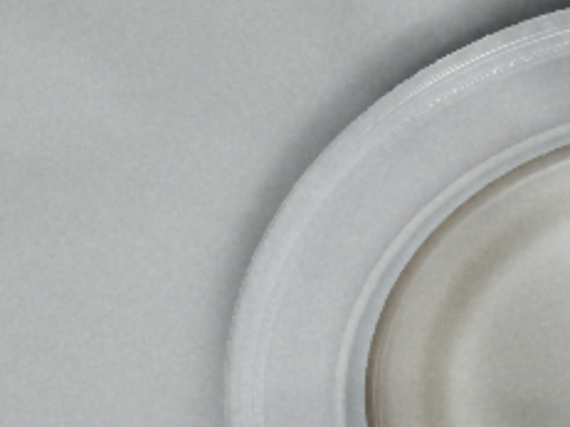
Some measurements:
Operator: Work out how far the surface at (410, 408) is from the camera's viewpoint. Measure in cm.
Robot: 30.0 centimeters.
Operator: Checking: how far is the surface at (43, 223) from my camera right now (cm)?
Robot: 29.5 centimeters.
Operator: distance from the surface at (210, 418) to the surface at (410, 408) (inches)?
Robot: 1.8 inches.
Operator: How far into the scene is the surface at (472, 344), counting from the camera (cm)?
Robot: 29.1 centimeters.
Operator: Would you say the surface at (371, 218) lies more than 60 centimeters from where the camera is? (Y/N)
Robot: N.
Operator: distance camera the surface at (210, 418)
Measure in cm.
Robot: 31.1 centimeters.
